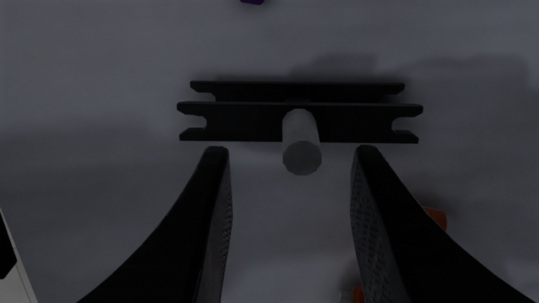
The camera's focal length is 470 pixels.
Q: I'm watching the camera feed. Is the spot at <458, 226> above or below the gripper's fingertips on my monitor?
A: Below.
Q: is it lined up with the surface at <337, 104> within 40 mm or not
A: Yes.
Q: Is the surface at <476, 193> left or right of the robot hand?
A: right
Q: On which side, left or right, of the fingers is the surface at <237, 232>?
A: left
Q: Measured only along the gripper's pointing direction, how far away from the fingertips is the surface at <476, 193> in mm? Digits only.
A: 50
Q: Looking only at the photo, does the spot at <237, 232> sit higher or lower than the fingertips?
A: Lower.
